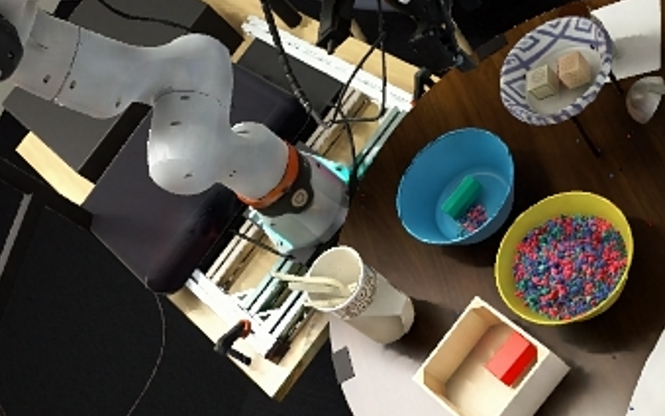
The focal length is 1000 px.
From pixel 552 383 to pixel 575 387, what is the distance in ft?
0.092

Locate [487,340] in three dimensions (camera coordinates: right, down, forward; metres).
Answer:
(0.200, 0.171, 1.283)

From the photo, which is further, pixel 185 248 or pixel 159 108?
pixel 185 248

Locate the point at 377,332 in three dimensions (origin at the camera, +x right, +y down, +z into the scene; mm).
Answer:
(61, 167, 1336)

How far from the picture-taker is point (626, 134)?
1312 mm

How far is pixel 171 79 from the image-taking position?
1426mm

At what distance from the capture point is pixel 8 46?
1205mm

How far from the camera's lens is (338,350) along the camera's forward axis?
1417 mm

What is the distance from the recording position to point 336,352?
4.650 feet

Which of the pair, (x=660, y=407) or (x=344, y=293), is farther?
(x=344, y=293)

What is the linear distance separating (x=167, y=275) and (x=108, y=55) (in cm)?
54.2

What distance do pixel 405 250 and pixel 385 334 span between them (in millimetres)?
147

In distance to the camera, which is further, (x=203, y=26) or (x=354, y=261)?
(x=203, y=26)

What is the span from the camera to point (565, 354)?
3.991ft

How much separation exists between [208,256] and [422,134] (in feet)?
1.733

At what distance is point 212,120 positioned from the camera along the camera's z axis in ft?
4.657

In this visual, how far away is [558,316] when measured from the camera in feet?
3.927
